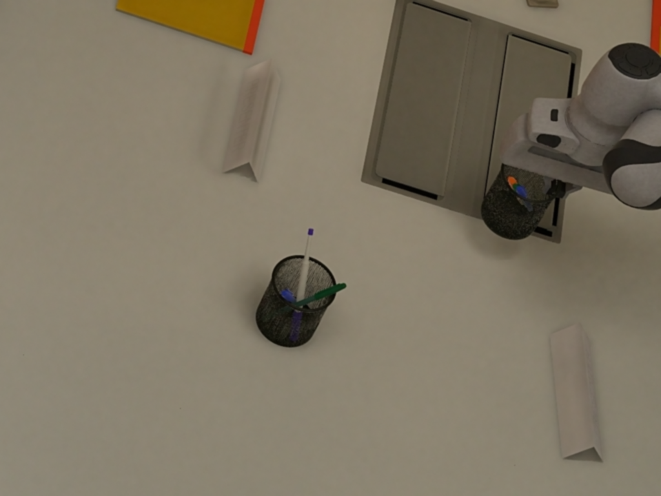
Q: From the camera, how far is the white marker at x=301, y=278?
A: About 2.78 m.
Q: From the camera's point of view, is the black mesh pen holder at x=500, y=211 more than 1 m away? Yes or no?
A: yes
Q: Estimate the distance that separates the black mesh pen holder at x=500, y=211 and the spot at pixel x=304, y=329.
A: 0.34 m or so.
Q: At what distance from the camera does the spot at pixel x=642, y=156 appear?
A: It's 2.63 m away.
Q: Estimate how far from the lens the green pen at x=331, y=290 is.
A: It's 2.76 m away.
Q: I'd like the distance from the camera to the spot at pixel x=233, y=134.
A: Close to 2.99 m.
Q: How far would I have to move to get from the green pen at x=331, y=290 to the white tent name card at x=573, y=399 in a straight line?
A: About 0.39 m.
